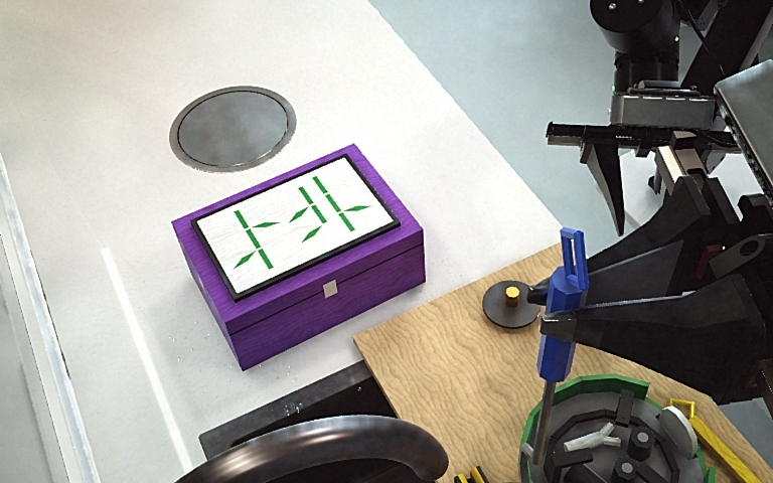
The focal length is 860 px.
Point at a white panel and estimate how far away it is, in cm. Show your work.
Position in the image: (252, 255)
Opposite edges: (212, 261), (372, 187)
Size in the image = sqrt((372 - 212)^2 + (261 - 187)^2) = 176 px
True size ≈ 18.9 cm
Depth = focal length * true size / size in the image = 860 * 18.9 / 176 = 92.4 cm
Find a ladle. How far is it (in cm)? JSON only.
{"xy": [738, 471], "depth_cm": 77.6}
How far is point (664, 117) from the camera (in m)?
0.678
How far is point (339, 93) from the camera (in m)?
1.189
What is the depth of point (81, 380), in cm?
91.3
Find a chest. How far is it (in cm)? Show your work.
Position in the image: (373, 280)
Opposite edges: (204, 297), (401, 201)
Size in the image = sqrt((401 - 204)^2 + (297 - 201)^2) = 219 px
True size ≈ 23.1 cm
Depth = focal length * true size / size in the image = 860 * 23.1 / 219 = 90.7 cm
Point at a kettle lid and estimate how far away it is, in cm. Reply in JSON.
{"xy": [502, 299], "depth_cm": 91.7}
